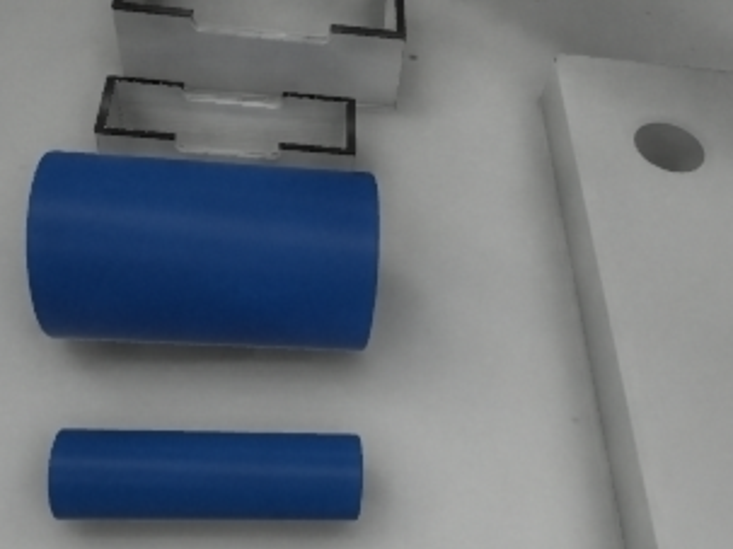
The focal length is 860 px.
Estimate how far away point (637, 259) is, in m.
0.178
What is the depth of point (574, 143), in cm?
19.6
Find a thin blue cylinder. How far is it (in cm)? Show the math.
Pixel: (168, 482)
Opposite edges: (48, 474), (362, 474)
Size in the image = 362 − 48 = 314 px
Real size ≈ 4.9 cm
Distance from the camera = focal length × real size / size in the image = 860 × 4.9 / 314 = 13.4 cm
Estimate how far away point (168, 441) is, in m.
0.139
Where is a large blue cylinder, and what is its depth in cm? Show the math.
Pixel: (197, 245)
Opposite edges: (26, 242), (377, 266)
Size in the image = √((377 − 26)² + (266 − 242)²) = 352 px
Real size ≈ 5.7 cm
Distance from the camera = focal length × real size / size in the image = 860 × 5.7 / 352 = 13.9 cm
